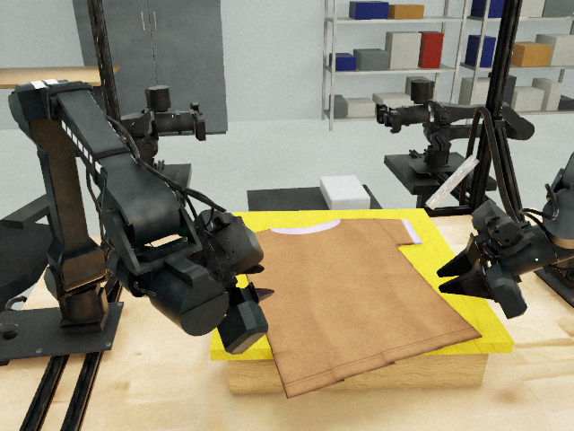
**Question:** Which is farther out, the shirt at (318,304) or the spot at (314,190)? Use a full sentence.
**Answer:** Between the shirt at (318,304) and the spot at (314,190), the object deeper in the scene is the spot at (314,190).

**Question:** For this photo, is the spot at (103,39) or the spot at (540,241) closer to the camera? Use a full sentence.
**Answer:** Between the spot at (103,39) and the spot at (540,241), the lens is nearest to the spot at (540,241).

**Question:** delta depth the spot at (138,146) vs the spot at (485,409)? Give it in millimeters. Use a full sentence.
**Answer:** The spot at (138,146) is farther from the camera than the spot at (485,409) by 665 mm.

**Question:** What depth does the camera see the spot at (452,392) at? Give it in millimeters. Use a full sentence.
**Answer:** The camera is separated from the spot at (452,392) by 709 mm.

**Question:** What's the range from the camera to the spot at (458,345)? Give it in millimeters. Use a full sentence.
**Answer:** The distance from the camera to the spot at (458,345) is 655 mm.

